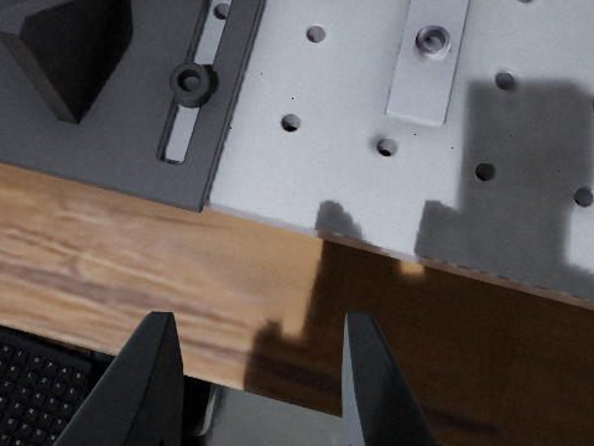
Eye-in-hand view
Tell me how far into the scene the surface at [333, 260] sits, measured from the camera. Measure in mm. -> ~201 millimetres
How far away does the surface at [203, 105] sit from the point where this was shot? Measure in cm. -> ~19.0 centimetres
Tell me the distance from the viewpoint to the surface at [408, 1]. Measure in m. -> ~0.200 metres
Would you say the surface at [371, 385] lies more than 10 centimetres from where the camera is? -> no
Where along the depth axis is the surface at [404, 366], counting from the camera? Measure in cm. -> ~19.5 centimetres
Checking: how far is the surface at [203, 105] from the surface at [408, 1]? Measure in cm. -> ~6.0 centimetres
